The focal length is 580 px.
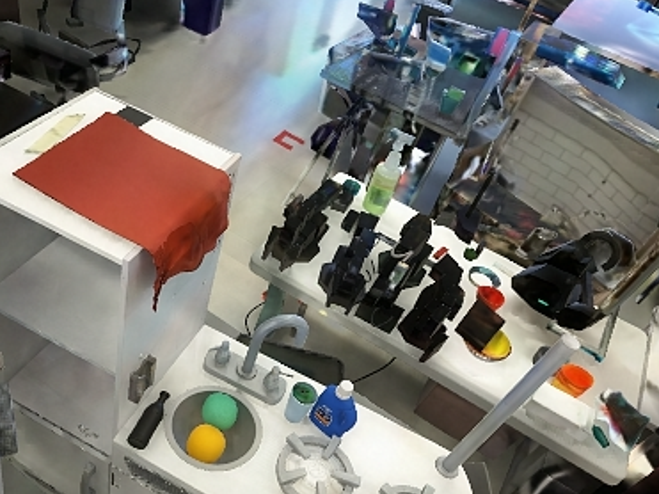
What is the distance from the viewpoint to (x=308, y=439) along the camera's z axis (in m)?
0.956

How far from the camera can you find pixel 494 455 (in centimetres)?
213.1

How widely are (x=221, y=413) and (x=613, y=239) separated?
148.3 cm

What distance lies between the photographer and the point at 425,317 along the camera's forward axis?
1599 millimetres

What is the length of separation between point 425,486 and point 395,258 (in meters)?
0.840

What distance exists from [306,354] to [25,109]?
1.199 meters

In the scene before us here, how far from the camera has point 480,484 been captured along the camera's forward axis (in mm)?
1139

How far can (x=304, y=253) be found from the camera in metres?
1.749

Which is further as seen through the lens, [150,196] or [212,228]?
[212,228]

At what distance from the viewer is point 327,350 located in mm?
2307

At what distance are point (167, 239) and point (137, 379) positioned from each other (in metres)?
0.250

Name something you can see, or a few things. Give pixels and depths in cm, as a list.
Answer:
- red cloth (174, 223): 69.8 cm

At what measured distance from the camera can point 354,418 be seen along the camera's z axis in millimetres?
941

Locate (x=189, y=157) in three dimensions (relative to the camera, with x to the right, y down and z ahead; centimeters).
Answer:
(-19.8, -12.1, 80.6)

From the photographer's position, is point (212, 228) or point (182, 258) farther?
point (212, 228)

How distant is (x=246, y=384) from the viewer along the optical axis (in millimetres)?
997

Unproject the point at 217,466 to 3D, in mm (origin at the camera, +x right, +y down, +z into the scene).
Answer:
(-180, 351, 877)
